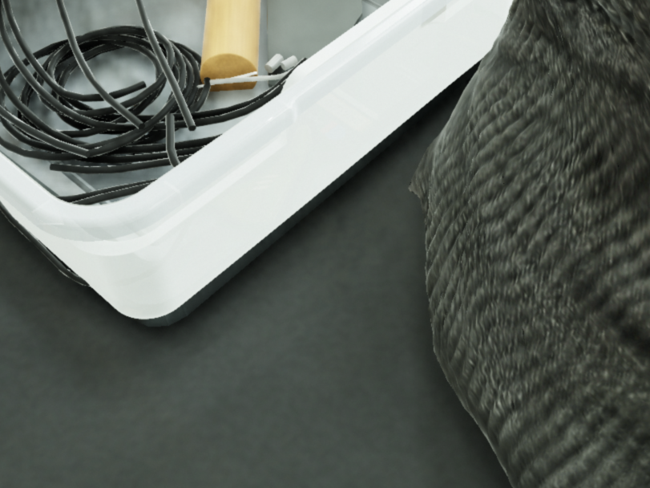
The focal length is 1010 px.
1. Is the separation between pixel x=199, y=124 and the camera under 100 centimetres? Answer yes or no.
Yes
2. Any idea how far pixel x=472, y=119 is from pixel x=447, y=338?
12.0 centimetres
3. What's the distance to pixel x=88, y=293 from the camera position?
61.1 centimetres
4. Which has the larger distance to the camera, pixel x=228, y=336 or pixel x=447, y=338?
Pixel x=228, y=336
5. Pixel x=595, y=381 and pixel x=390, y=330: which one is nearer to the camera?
Pixel x=595, y=381
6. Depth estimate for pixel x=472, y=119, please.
53.8 centimetres
